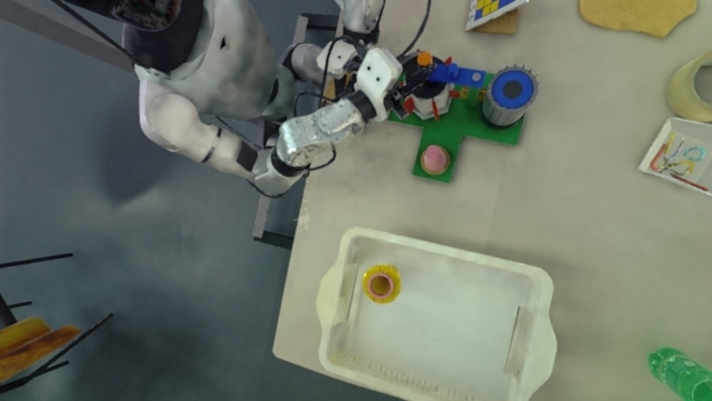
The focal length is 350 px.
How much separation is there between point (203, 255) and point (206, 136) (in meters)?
1.367

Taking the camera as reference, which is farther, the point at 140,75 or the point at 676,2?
the point at 676,2

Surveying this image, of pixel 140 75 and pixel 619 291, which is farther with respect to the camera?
pixel 619 291

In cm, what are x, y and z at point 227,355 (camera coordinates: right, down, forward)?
(-62.9, 75.6, 170.3)

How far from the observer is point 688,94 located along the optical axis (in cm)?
55.5

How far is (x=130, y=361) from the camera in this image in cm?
185.4

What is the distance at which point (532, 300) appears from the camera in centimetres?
58.6

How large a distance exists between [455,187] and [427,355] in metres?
0.324

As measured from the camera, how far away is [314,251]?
2.515 feet

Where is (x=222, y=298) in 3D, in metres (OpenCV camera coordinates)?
(-0.661, 0.482, 1.715)

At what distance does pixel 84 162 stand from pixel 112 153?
0.202 m

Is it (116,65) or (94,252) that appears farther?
(94,252)

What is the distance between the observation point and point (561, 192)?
0.644m

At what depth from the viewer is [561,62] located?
64.6 cm

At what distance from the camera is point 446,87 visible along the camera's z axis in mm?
589

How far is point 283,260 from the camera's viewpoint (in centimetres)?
163.3

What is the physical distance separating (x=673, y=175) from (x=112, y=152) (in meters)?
2.294
